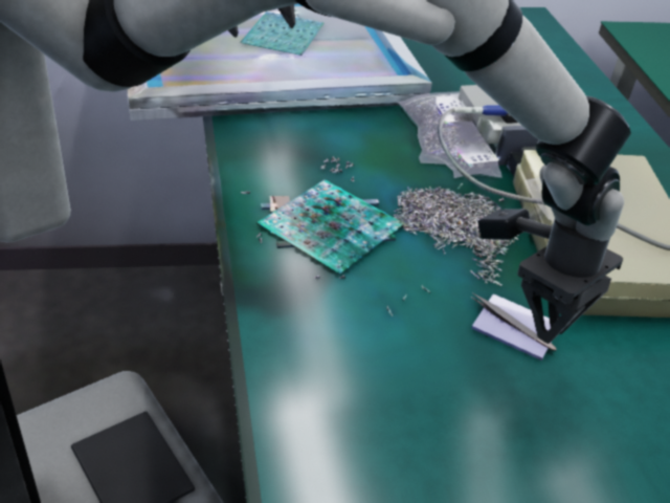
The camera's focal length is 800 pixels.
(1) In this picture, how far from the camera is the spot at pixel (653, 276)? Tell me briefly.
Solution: Looks like 99.7 centimeters.
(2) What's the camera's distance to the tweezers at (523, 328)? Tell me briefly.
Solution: Close to 98.0 centimeters.
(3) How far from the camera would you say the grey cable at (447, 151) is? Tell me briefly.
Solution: The grey cable at (447, 151) sits about 119.3 centimeters away.
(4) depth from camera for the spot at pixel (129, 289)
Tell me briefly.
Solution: Somewhere near 205.0 centimeters.
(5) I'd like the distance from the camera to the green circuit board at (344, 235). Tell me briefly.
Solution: Maybe 109.5 centimeters.
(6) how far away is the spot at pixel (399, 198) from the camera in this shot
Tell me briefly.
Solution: The depth is 117.6 centimeters.
